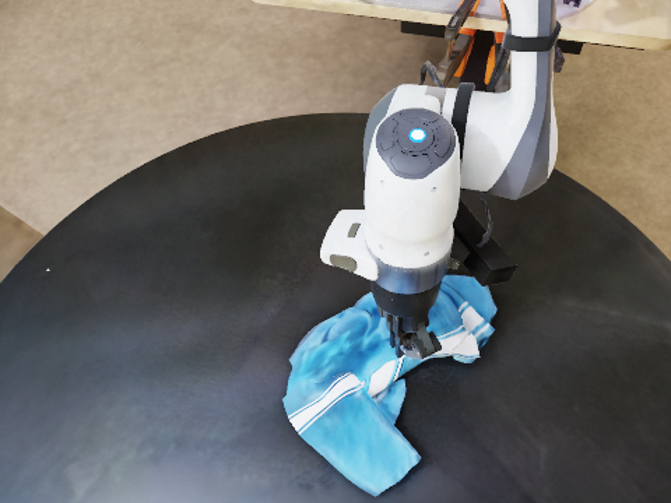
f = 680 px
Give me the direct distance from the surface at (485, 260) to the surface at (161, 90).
Approximately 170.7 cm.
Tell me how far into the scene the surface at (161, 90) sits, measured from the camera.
Approximately 216.8 cm.
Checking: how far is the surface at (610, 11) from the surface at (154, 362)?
Approximately 84.6 cm.
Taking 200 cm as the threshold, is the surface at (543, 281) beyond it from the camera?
No.
